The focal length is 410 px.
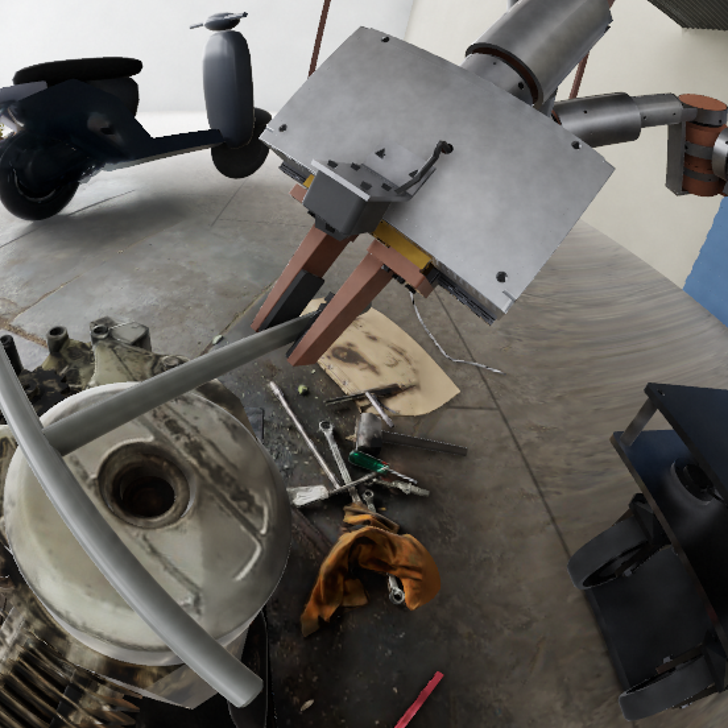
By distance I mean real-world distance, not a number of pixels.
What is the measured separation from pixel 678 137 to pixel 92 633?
0.76m

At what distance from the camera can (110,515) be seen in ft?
0.40

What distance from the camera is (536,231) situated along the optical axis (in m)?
0.14

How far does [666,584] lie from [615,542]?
0.31m

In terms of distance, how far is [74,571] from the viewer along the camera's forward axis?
101 millimetres

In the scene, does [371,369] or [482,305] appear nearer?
[482,305]

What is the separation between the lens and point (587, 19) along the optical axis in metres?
0.13

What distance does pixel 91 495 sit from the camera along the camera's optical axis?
4.88 inches

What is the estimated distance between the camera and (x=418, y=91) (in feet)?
0.50

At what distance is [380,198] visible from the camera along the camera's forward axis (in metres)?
0.13

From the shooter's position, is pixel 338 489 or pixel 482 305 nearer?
pixel 482 305

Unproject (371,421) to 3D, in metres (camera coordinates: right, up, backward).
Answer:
(0.014, -0.114, -0.803)

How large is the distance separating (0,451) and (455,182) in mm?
245

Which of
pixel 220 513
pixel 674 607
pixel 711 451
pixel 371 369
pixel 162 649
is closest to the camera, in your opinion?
pixel 162 649

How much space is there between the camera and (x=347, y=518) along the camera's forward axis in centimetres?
62.8

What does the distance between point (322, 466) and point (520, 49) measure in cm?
68.1

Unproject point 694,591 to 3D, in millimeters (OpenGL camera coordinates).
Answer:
(684, -475, -547)
